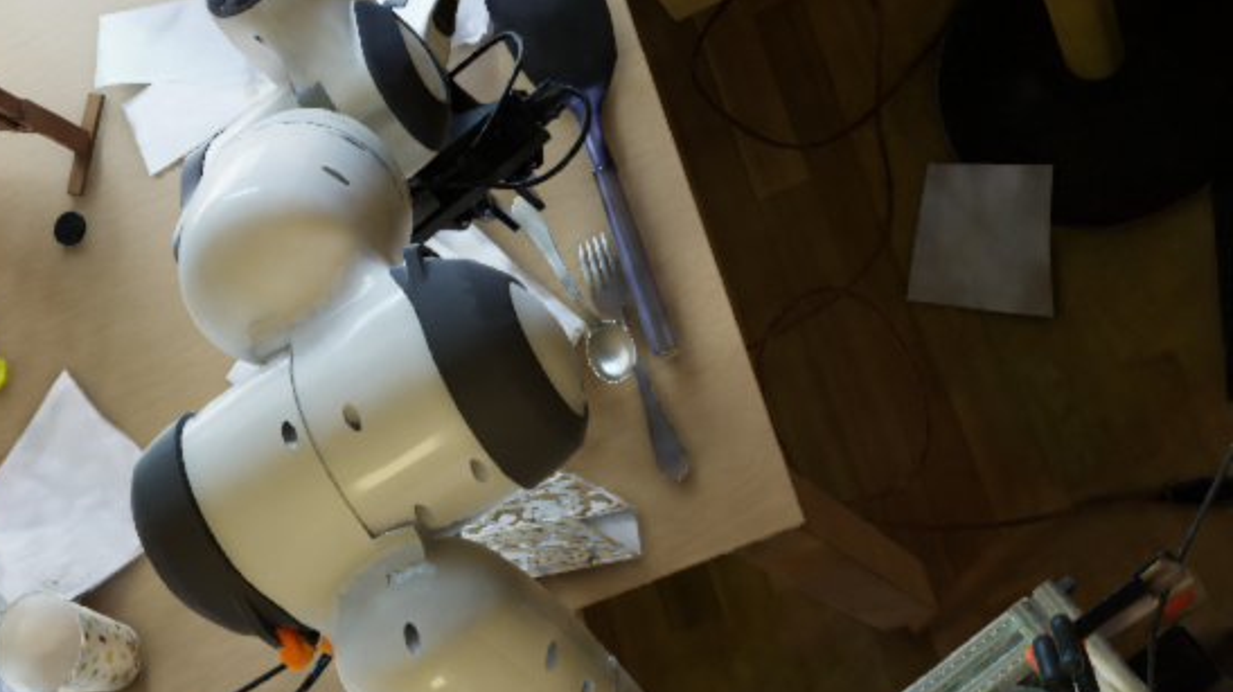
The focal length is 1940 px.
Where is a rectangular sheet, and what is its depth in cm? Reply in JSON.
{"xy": [956, 251], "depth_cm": 217.2}
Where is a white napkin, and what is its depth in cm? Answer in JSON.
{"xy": [82, 537], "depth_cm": 167.0}
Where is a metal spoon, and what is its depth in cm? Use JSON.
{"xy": [614, 339], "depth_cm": 142.4}
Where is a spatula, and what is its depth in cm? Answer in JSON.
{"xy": [535, 10], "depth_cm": 156.0}
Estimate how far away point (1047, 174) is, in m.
2.117
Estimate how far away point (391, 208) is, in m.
0.949
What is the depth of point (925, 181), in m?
2.184
